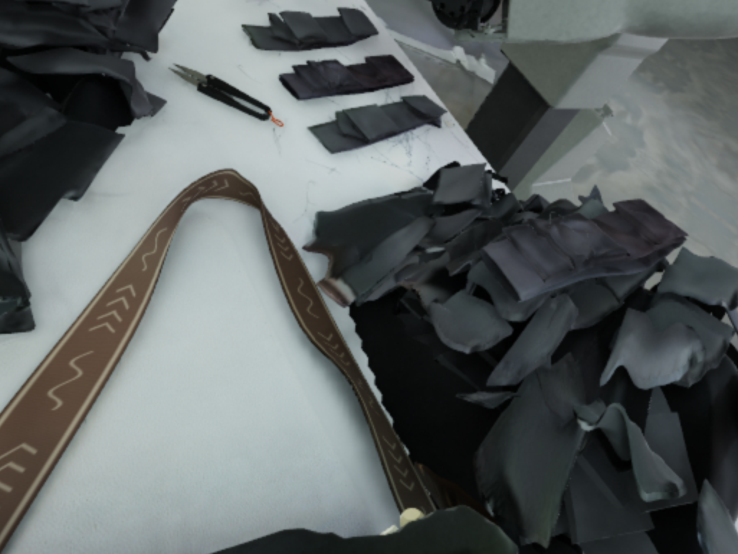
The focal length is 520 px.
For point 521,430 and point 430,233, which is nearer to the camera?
point 521,430

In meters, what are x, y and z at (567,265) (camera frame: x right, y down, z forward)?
(0.128, -0.008, 0.326)

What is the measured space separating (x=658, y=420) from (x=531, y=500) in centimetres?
10.7

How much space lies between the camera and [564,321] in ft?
1.11

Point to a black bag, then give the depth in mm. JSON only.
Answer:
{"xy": [443, 540], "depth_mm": 201}

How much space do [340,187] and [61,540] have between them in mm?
355

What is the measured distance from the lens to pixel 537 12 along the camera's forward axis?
52.1 centimetres

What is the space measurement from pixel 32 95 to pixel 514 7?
45.0 cm

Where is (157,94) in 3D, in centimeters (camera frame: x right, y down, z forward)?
(-20.1, -17.5, 50.0)

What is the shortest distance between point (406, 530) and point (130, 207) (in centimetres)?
32.9

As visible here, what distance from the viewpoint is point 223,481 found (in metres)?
0.33

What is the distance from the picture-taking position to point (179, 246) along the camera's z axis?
411 millimetres

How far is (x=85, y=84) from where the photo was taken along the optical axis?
415 mm

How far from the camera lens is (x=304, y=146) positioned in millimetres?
538

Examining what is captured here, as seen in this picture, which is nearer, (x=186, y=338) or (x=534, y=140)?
(x=186, y=338)

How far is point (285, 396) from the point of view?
1.222ft

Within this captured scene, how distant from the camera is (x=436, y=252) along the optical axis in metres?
0.39

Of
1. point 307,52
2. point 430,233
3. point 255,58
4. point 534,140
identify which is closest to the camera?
point 430,233
